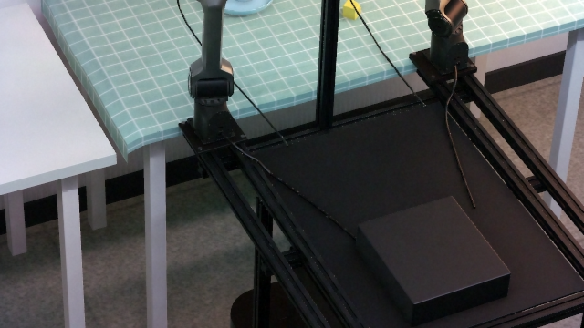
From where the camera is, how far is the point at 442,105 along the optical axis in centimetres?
474.5

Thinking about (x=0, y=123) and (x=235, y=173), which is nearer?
(x=0, y=123)

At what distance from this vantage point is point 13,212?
5220 mm

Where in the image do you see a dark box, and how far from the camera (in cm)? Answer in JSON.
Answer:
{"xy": [453, 269], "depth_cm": 420.3}

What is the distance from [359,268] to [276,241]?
3.652 feet

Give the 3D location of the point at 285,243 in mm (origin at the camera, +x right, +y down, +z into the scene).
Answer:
(-18, 212, 5388)

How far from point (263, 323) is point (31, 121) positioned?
72.2cm

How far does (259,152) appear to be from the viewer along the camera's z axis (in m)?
4.570

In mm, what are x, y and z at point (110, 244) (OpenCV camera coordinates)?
(-479, 214, 5364)

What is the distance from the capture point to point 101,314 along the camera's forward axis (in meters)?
5.171

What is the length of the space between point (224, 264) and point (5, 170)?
1.003 meters

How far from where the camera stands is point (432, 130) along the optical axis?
4.637 metres

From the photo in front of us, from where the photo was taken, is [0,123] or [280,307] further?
[280,307]

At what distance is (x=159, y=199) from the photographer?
4793mm

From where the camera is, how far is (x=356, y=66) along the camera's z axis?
15.626 feet

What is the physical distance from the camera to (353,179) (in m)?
4.505

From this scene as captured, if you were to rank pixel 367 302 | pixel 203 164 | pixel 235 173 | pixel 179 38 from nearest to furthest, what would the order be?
1. pixel 367 302
2. pixel 203 164
3. pixel 179 38
4. pixel 235 173

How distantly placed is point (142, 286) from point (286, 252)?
100.2cm
